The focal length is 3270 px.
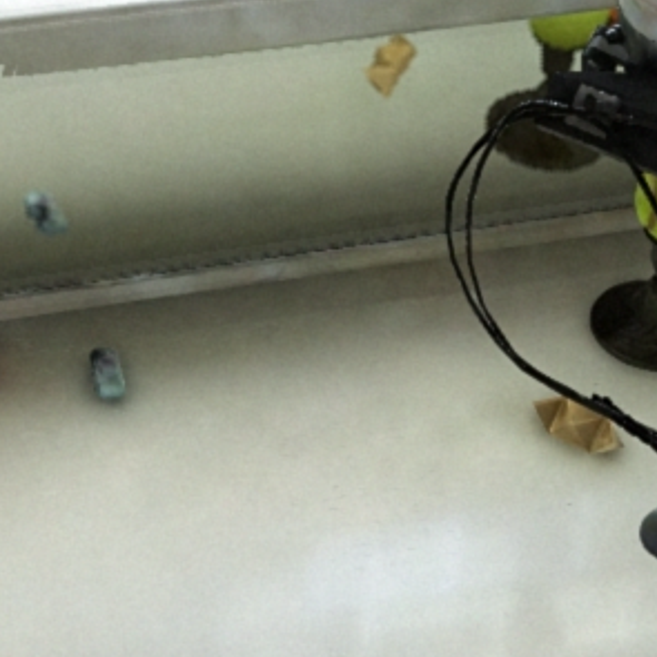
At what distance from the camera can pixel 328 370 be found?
2295 mm

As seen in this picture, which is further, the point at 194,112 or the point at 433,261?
the point at 433,261

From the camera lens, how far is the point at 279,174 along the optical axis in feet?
7.565

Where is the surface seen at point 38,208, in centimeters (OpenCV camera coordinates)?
(-20.0, -8.3, 225.8)

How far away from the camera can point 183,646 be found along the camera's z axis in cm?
208.8

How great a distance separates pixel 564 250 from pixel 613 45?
0.367m

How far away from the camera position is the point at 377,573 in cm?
215.2

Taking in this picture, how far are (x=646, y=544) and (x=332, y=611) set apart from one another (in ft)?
1.032

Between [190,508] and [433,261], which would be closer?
[190,508]

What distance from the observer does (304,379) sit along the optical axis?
7.499 ft

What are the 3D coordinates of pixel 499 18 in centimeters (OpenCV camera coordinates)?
(11.8, -21.3, 226.6)

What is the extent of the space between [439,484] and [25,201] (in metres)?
0.344

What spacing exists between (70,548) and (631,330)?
0.451 meters

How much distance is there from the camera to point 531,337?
7.675 feet

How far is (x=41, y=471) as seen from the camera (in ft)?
7.204

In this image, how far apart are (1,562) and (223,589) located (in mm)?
146

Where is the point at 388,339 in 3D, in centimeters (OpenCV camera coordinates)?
(4.3, 0.8, 232.4)

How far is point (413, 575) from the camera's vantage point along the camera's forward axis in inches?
84.78

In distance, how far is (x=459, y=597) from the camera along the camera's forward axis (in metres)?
2.142

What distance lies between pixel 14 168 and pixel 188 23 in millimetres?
158
